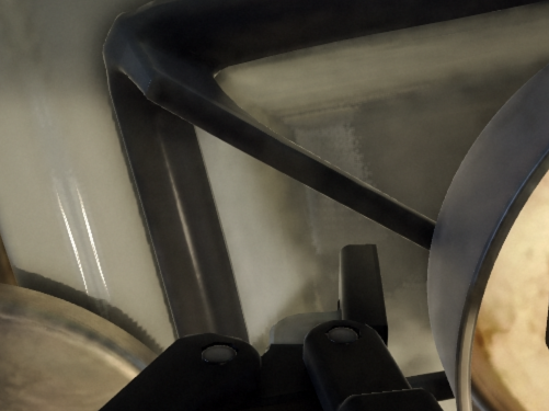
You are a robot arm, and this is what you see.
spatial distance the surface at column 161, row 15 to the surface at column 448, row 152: 106mm.
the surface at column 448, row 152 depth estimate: 276mm.
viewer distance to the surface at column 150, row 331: 265mm.
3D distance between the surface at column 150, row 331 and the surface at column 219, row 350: 147mm.
